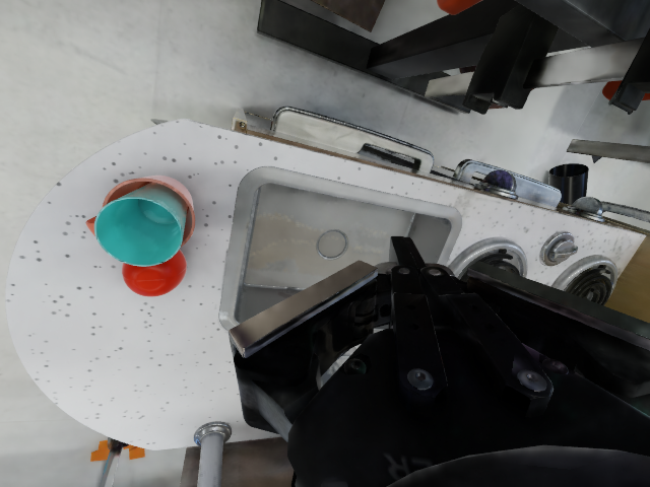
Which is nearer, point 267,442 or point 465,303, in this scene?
point 465,303

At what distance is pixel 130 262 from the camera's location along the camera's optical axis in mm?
210

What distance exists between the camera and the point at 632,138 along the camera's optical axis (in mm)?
1076

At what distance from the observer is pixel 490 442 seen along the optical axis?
0.06 meters

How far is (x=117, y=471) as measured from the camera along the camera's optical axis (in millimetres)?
1141

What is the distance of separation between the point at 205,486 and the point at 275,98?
0.75 metres

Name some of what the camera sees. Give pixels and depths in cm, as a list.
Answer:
- turquoise cup (160,224): 26.2 cm
- dark purple knob (509,186): 38.6 cm
- stove knob (569,249): 39.1 cm

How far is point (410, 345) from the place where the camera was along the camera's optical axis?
0.250 feet

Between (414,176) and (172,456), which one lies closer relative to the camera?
(414,176)

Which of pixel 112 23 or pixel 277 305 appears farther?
pixel 112 23

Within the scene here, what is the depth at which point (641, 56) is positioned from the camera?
130mm

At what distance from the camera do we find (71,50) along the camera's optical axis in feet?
2.09

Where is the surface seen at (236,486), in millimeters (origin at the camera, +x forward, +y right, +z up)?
(361, -102, -285)

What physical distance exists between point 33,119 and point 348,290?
2.880 feet

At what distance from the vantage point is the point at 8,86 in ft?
2.10

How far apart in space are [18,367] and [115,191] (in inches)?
41.13

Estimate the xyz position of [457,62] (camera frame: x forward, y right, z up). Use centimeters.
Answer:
(48.3, 21.9, 29.7)

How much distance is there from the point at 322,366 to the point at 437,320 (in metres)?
0.04
